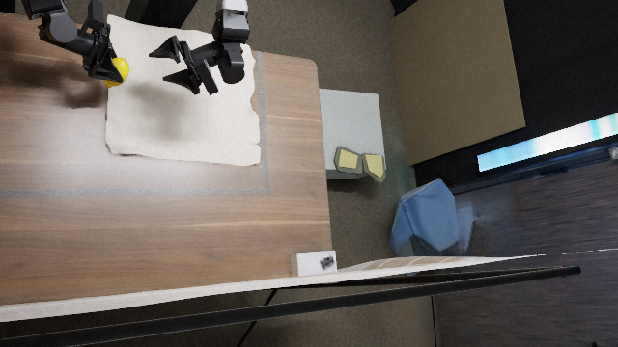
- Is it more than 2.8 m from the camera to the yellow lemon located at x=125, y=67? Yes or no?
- No
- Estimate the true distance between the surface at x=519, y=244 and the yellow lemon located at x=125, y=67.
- I'd say 1.97 m.
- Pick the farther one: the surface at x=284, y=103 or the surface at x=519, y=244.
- The surface at x=519, y=244 is further.
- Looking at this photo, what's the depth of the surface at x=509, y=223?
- That's 2.54 m.
